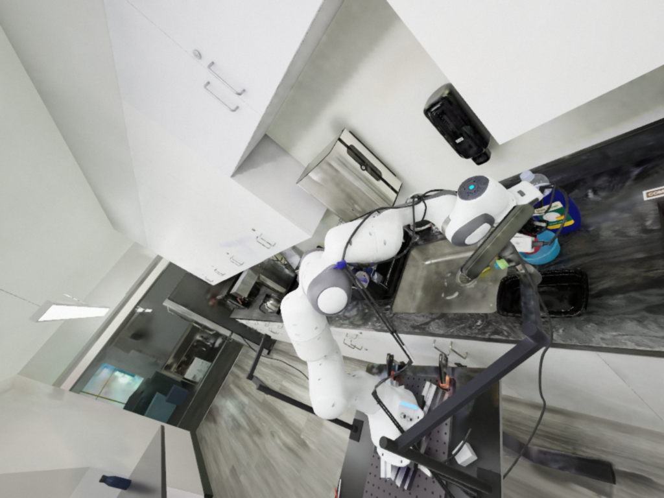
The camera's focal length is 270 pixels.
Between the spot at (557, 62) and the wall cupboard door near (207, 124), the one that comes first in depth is the spot at (557, 62).
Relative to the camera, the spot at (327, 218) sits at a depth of 72.8 in.
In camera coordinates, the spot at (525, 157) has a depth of 38.5 in.
